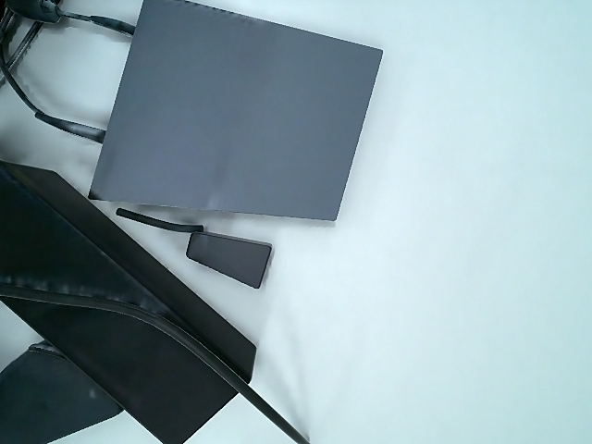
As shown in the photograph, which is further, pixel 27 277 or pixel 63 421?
pixel 63 421

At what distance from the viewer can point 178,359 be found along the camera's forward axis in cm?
15.5

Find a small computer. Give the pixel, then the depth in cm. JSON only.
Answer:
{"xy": [301, 110], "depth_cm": 17.6}

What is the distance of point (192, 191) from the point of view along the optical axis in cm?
17.3

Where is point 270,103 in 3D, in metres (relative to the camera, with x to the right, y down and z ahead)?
(-0.018, -0.085, 0.175)

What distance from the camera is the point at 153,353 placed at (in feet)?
0.506

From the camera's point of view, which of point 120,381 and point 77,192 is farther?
point 77,192

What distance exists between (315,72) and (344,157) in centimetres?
6.4

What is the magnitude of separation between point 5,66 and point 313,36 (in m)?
0.220

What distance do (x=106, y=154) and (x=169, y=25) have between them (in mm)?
99

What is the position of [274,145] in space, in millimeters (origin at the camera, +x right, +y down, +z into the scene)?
(-16, -55, 176)

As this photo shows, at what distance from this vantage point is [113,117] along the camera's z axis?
0.551 ft

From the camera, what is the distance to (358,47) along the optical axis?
0.178 m

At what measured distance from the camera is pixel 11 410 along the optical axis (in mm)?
168

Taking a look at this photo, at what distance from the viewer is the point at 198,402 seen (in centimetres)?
15.7

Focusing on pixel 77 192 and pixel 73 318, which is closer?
pixel 73 318

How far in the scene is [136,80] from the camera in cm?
16.8

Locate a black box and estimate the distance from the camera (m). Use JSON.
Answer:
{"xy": [231, 254], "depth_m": 0.177}

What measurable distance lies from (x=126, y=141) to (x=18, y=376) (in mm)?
177
